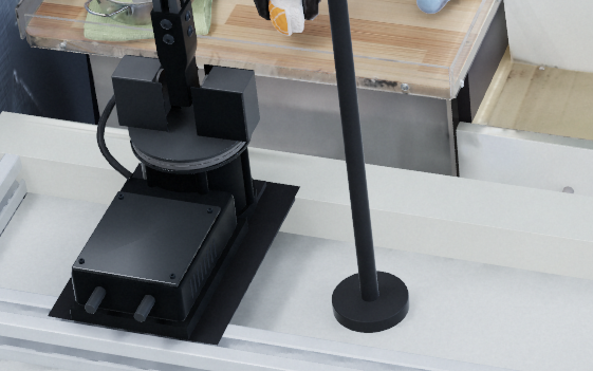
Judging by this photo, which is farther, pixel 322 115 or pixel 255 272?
pixel 322 115

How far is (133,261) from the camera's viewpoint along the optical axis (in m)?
2.025

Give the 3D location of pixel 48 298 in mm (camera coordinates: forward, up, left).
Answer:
(2082, -87, 192)

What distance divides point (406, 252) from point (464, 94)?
21.5 centimetres

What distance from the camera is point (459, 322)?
6.804ft

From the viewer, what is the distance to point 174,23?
2.022 m

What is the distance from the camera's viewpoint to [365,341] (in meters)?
2.068

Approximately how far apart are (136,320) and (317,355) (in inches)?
5.48

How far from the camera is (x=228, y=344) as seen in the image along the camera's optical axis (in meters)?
2.036

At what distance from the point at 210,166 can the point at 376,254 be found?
165mm

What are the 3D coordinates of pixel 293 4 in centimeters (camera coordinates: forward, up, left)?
(227.0, 15.2, 0.3)

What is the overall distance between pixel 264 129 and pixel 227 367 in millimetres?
398

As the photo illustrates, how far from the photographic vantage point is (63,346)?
2.075 meters

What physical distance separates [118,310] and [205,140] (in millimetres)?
150

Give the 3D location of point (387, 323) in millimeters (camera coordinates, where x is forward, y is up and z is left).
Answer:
(2071, -106, -70)

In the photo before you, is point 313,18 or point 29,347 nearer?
point 29,347

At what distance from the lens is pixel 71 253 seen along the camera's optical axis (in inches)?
85.96

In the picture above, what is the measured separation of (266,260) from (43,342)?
0.642 feet

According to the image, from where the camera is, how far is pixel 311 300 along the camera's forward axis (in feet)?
6.924

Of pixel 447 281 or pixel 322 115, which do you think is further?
pixel 322 115

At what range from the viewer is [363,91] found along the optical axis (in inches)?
90.43
